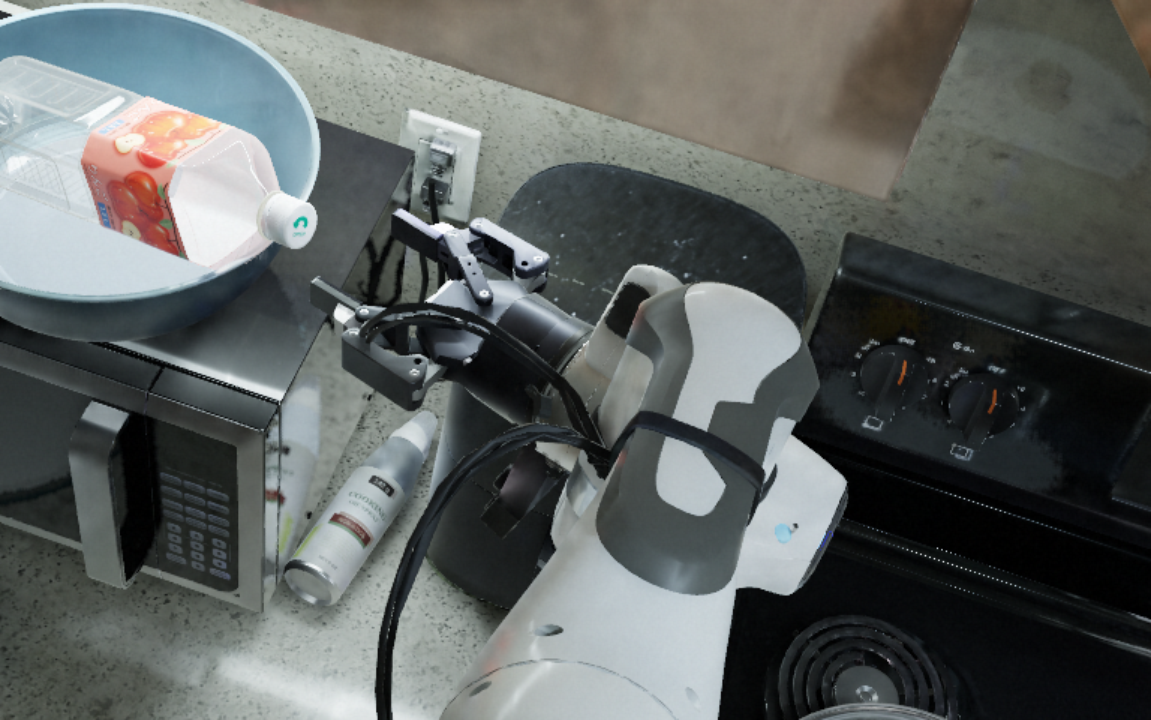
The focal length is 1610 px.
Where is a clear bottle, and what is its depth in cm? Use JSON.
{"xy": [176, 180], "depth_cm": 103.1}
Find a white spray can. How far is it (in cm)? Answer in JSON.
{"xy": [369, 509], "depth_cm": 138.4}
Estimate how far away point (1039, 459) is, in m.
1.288
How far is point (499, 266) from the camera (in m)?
1.043
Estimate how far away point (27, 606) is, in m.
1.333
